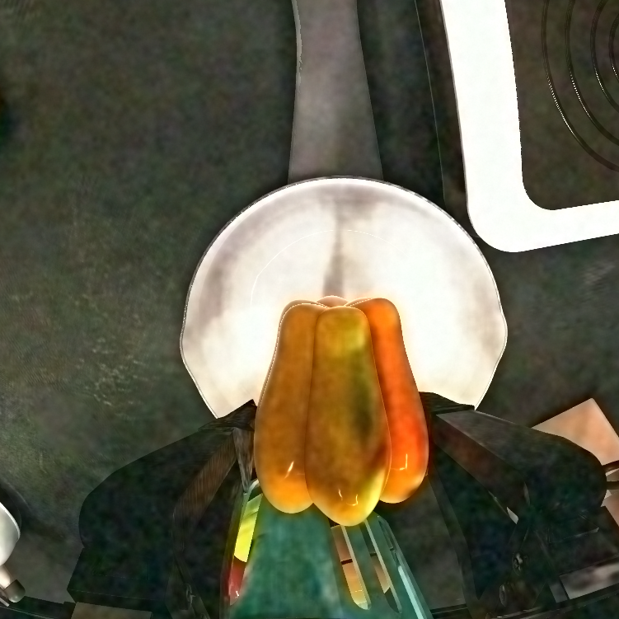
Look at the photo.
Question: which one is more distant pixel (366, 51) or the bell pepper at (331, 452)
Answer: Pixel (366, 51).

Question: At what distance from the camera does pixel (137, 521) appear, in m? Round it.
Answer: 0.07 m.

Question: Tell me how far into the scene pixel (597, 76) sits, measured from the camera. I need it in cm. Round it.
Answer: 11 cm.

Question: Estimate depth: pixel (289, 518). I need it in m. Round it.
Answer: 0.20 m.

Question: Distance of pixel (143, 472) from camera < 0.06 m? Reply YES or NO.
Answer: NO.

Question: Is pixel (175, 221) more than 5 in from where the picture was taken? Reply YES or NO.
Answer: YES.

